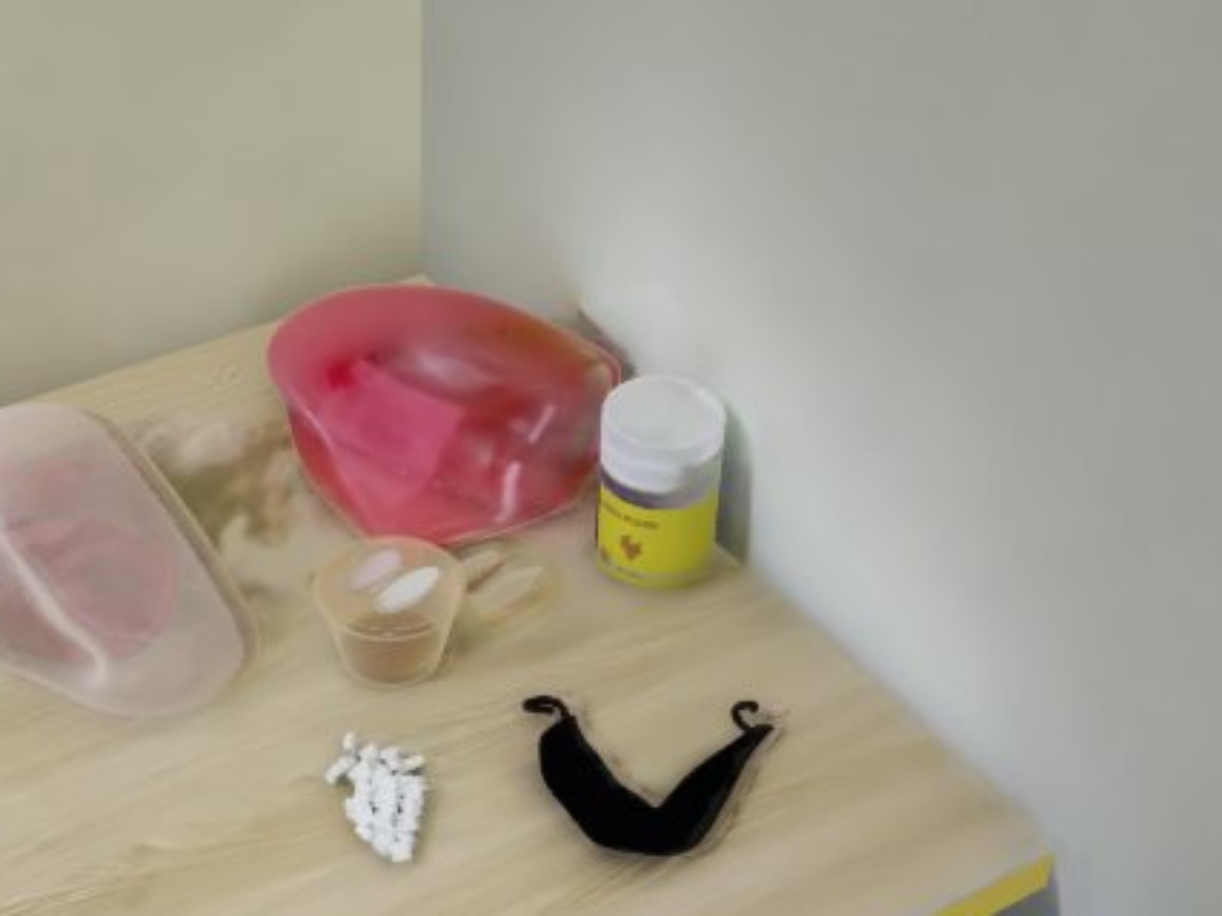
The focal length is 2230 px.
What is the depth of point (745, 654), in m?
1.223
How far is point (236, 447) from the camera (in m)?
1.357
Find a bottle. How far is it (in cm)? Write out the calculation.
Position in the image: (668, 516)
Edge pixels: (598, 508), (714, 519)
Size in the image = sqrt((714 - 598)**2 + (519 - 508)**2) = 117 px
True size ~ 6.6 cm
Distance from the camera = focal length * true size / size in the image = 2230 * 6.6 / 117 = 125.8 cm
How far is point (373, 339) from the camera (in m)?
1.323
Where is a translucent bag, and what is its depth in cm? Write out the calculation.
Position in the image: (47, 513)
Edge pixels: (38, 680), (139, 443)
Size in the image = sqrt((139 - 38)**2 + (680 - 443)**2) = 258 px
True size ~ 13.9 cm
Distance from the camera = focal length * true size / size in the image = 2230 * 13.9 / 258 = 120.1 cm
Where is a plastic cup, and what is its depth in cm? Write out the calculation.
Position in the image: (373, 582)
Edge pixels: (390, 536), (390, 686)
Size in the image = 686 - 536 = 150 px
True size ~ 8.3 cm
Distance from the camera = focal length * true size / size in the image = 2230 * 8.3 / 150 = 123.4 cm
